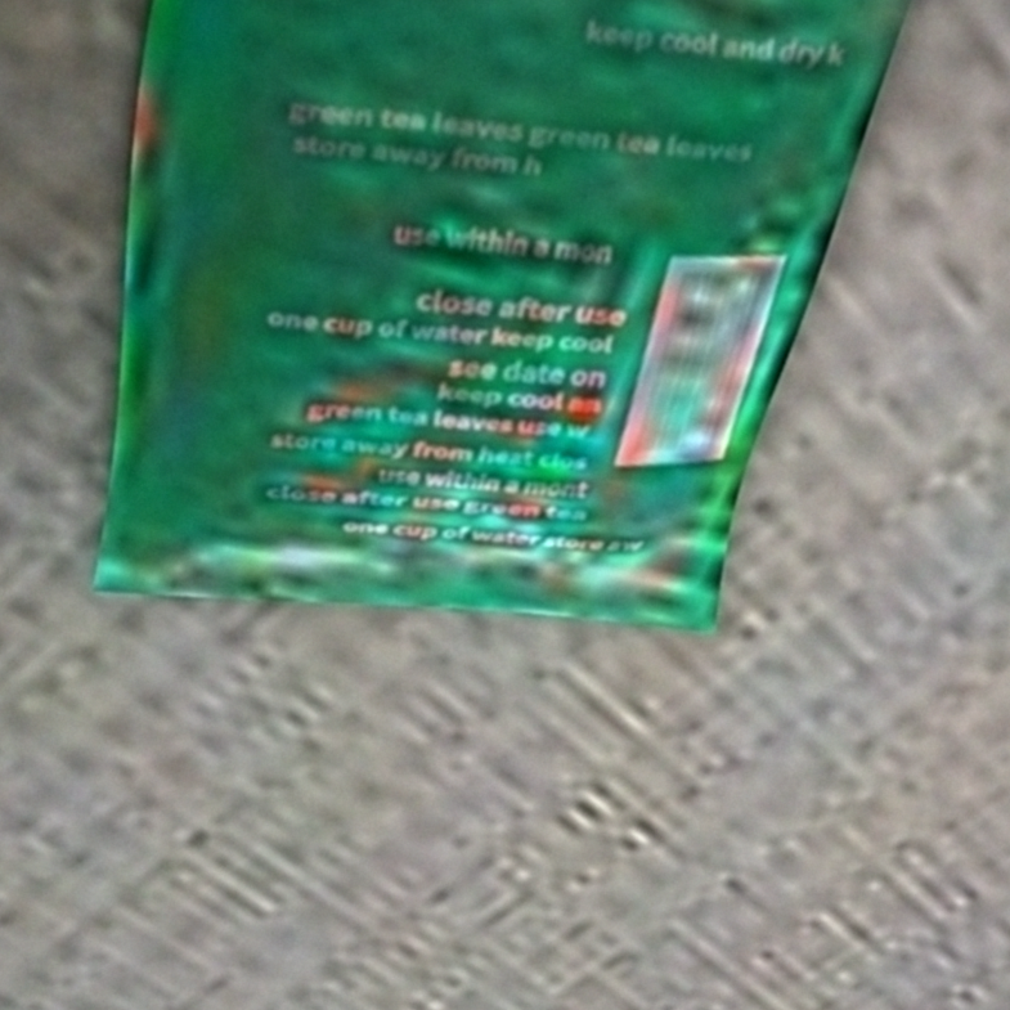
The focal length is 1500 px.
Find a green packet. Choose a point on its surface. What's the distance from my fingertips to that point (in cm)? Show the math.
Where the fingertips would meet: at (429, 888), depth ≈ 9.1 cm
Green packet: at (492, 169), depth ≈ 16.7 cm
Forward = object depth - fingertip depth = 16.7 - 9.1 = 7.6 cm
Right of the fingertips ≈ 0.5 cm
Down from the fingertips ≈ -6.1 cm
Total distance = √(forward² + right² + down²) = √(7.6² + 0.5² + (-6.1)²) = 9.8 cm
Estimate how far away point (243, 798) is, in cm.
22.4
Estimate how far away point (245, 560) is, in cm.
19.8
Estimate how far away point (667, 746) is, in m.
0.23
